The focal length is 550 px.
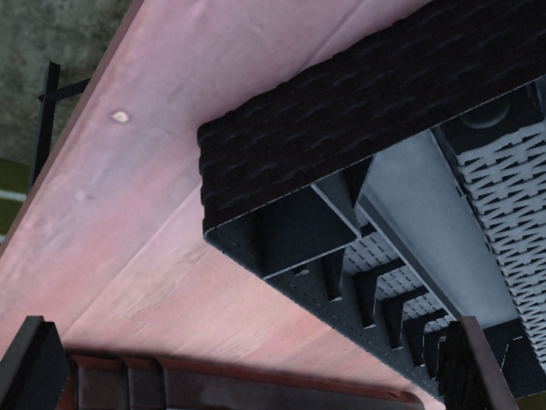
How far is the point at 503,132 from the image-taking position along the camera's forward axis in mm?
297

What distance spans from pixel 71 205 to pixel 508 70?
0.941ft

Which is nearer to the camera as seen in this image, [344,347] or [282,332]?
[282,332]

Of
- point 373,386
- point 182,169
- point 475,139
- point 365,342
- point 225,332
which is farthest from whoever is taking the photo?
point 373,386

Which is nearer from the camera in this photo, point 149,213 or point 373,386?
point 149,213

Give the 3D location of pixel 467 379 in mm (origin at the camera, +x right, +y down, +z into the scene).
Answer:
(43, 38, 120)

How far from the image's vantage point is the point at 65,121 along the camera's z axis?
130.5 centimetres

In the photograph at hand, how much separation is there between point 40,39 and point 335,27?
100.1 cm

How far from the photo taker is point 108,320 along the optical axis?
525 millimetres

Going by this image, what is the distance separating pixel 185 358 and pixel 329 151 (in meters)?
0.43

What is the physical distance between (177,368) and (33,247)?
24.3cm

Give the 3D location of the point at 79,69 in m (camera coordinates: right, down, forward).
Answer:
(-0.419, -0.294, 1.188)

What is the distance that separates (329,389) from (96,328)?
0.34m

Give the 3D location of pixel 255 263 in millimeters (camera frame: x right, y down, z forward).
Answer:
(-11, 36, 333)

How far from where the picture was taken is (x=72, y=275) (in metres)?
0.45

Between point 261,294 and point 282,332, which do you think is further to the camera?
point 282,332

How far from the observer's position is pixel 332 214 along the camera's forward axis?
33.0 centimetres

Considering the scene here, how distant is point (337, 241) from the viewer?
319 mm

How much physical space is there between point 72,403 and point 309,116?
0.39 metres

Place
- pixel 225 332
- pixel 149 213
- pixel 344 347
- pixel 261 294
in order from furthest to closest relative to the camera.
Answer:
pixel 344 347, pixel 225 332, pixel 261 294, pixel 149 213

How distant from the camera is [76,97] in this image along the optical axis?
1.25 metres

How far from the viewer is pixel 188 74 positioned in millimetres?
300

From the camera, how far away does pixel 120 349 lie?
583mm
